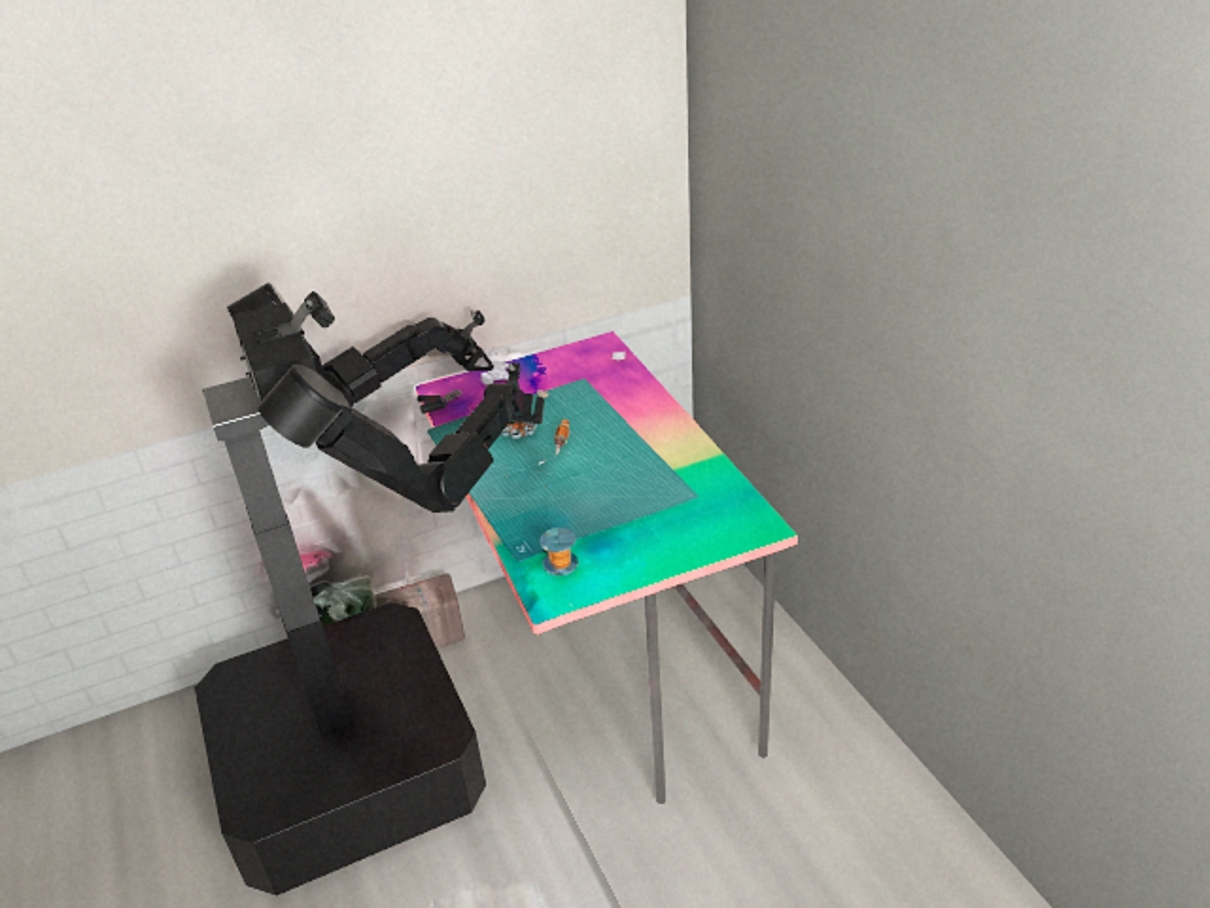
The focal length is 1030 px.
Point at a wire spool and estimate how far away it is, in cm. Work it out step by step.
Pixel: (562, 541)
Opposite edges: (556, 527), (560, 575)
Span in the image = sqrt((560 - 556)^2 + (575 - 527)^2) = 48 px
Real span: about 9.8 cm
Distance from the camera = focal length * real span / span in the image = 1030 * 9.8 / 48 = 210.3 cm
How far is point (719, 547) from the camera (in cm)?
218.1
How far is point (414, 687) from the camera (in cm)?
263.7
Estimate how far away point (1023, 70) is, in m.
1.684
